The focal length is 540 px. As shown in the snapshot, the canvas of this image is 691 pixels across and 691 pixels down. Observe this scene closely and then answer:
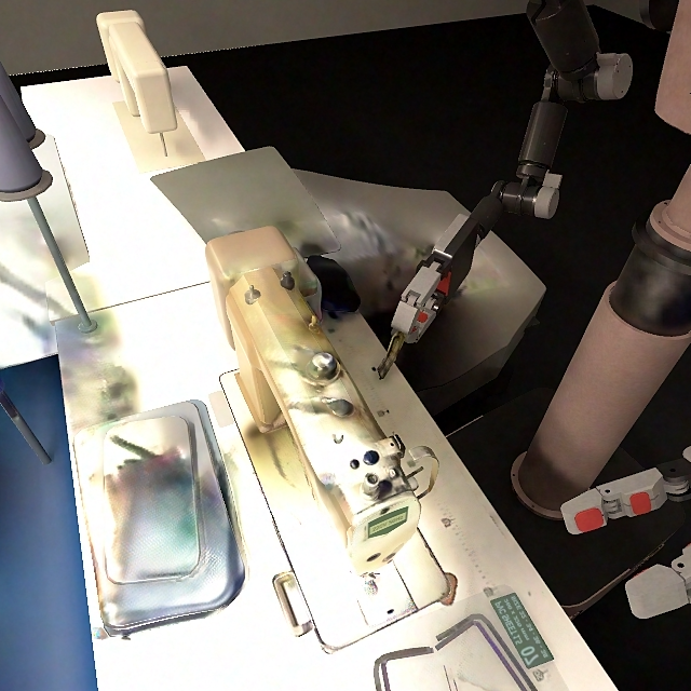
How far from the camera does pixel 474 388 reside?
154.6 cm

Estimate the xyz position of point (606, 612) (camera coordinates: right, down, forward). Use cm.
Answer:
(66.6, 68.3, 138.1)

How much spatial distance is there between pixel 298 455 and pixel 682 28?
0.75 m

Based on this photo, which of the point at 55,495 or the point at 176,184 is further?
the point at 176,184

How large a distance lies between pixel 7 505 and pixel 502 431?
3.754ft

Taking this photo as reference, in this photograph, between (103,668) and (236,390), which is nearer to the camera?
(103,668)

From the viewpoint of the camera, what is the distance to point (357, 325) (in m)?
1.02

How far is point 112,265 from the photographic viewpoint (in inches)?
44.57

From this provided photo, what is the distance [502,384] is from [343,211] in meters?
0.83

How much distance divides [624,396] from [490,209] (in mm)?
431

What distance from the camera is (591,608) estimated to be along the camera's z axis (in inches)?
54.64

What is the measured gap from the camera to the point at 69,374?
92.4 cm

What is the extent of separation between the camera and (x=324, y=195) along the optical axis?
1476 millimetres

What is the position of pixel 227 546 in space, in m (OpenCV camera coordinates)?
(-0.154, 0.262, 0.703)

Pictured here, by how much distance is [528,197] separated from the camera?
3.505 ft

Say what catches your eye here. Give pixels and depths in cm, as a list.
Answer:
- rounded rectangular slab [145,601]: 64.2 cm
- folded olive strip [395,348]: 93.4 cm

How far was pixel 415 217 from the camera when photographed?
5.692ft

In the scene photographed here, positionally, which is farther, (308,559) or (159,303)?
(159,303)
